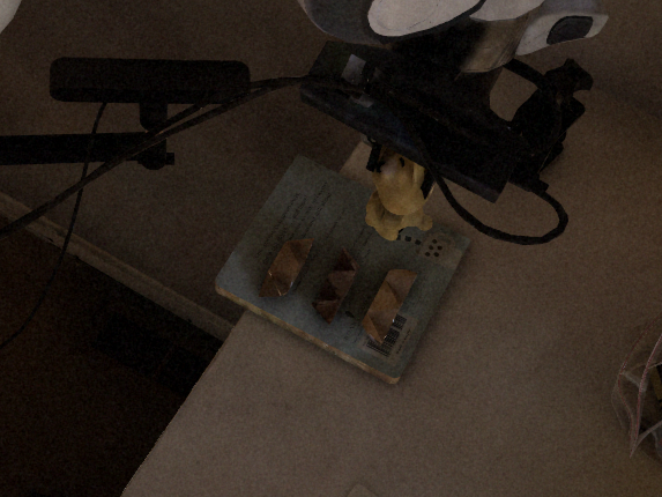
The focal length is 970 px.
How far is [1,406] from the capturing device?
186.3cm

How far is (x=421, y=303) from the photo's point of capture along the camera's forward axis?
85.1 centimetres

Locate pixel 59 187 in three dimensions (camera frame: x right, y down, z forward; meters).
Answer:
(-0.520, -0.116, 1.853)

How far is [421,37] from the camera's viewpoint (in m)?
0.574

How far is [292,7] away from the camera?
1.154 m

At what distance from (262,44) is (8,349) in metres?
0.996

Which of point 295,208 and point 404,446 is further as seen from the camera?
point 295,208

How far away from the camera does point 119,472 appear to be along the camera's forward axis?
6.016 ft

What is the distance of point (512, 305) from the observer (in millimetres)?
880

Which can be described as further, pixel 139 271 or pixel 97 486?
pixel 139 271

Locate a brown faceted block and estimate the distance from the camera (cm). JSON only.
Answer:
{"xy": [294, 253], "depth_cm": 83.8}

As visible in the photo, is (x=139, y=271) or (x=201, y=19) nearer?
(x=201, y=19)

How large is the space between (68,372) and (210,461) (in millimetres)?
1217

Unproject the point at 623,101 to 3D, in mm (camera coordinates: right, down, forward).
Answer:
(306, -154, 1016)

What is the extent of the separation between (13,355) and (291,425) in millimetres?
1268

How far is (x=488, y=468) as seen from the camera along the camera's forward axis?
0.802 meters

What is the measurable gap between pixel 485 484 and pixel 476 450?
3.0 cm

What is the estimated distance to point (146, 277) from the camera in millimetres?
1954
